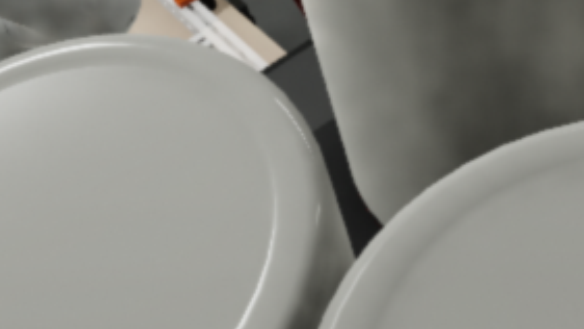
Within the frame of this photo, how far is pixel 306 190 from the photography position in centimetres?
12.1

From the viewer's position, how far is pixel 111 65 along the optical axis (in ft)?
0.48

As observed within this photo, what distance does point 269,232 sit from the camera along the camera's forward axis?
11.9cm

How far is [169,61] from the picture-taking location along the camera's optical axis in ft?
0.47

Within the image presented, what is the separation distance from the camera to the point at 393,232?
0.375 ft

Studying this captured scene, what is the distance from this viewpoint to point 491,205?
114 millimetres

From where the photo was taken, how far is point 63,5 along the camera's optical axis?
0.90m

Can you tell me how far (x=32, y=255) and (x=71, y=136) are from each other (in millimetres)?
21

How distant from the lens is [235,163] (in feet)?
0.42

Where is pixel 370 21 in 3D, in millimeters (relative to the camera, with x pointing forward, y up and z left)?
(165, 25, -14)

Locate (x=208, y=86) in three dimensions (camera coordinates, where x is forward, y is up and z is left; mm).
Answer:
(137, 11, 12)

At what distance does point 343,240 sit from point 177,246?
23 mm

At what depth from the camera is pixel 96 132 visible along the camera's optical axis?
5.41 inches

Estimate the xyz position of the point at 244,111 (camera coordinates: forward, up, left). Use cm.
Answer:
(13.2, 0.7, 0.7)
